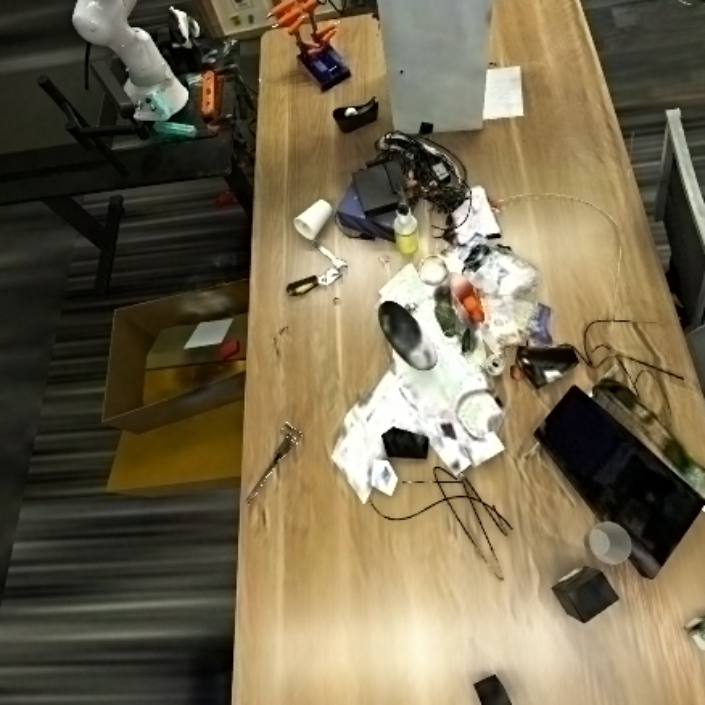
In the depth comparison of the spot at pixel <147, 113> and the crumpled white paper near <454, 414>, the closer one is the crumpled white paper near <454, 414>.
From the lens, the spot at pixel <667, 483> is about 4 feet away.
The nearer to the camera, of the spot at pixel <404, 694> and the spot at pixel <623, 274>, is the spot at pixel <404, 694>.
